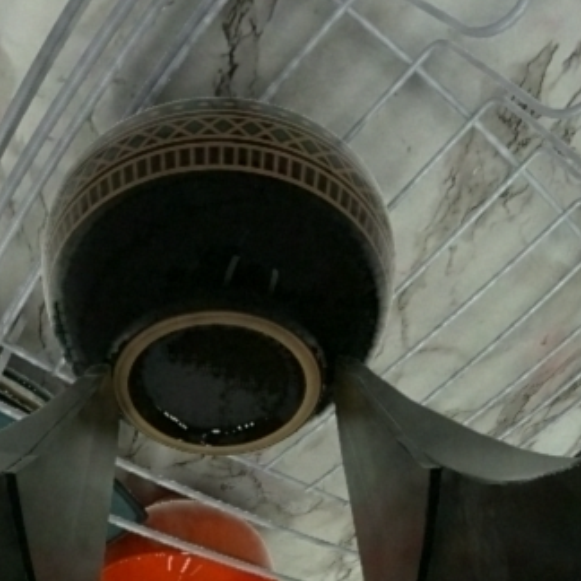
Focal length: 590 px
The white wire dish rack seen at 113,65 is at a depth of 142 millimetres.
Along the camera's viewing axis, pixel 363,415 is 115 millimetres out.
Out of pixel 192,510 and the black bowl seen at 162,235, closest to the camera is the black bowl seen at 162,235.
